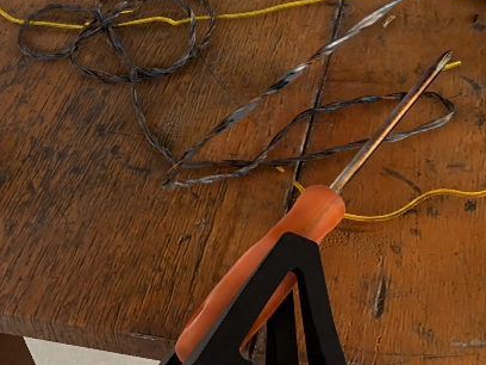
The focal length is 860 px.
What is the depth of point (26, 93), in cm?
68.9
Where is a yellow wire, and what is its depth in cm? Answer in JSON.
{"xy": [382, 218], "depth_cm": 53.9}
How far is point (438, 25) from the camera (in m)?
0.653
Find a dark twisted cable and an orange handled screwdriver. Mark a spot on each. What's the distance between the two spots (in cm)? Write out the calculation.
Dark twisted cable: at (86, 35), depth ≈ 69.7 cm
Orange handled screwdriver: at (326, 204), depth ≈ 34.7 cm
Offset in the image plane ≈ 18.7 cm
Depth offset = 69.7 − 34.7 = 35.0 cm
Straight-line distance = √(offset in the image plane² + depth offset²) = √(18.7² + 35.0²) = 39.7 cm
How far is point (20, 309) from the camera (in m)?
0.547
